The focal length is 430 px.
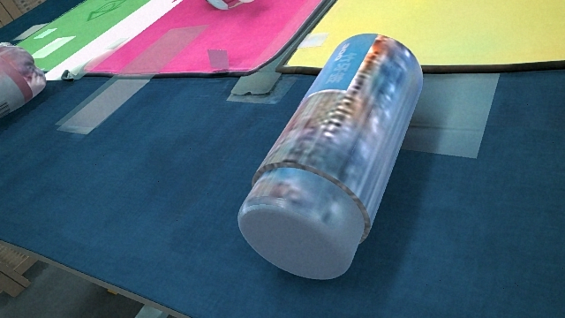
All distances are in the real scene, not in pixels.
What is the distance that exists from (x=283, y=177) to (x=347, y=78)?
62mm

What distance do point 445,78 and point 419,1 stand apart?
0.113 metres

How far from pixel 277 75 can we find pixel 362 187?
186 mm

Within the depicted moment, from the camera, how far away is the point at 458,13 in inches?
12.01

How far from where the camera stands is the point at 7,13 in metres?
1.213

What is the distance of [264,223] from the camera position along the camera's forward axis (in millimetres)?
161

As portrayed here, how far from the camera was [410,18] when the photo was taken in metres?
0.323

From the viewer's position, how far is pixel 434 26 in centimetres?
30.2

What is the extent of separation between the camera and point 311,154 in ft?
0.532

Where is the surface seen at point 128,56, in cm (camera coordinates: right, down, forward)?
(-17.2, -11.5, 48.0)

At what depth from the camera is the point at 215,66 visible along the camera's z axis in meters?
0.369

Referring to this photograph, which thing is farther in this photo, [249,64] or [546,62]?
[249,64]

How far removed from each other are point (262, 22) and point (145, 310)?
94.4cm

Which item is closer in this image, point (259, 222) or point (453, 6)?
point (259, 222)

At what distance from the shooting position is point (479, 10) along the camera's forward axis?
29.9cm

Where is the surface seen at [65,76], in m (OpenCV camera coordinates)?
(-0.249, -0.095, 0.493)

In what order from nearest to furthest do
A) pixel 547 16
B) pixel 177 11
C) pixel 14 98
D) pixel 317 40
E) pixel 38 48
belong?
pixel 547 16 < pixel 317 40 < pixel 14 98 < pixel 177 11 < pixel 38 48
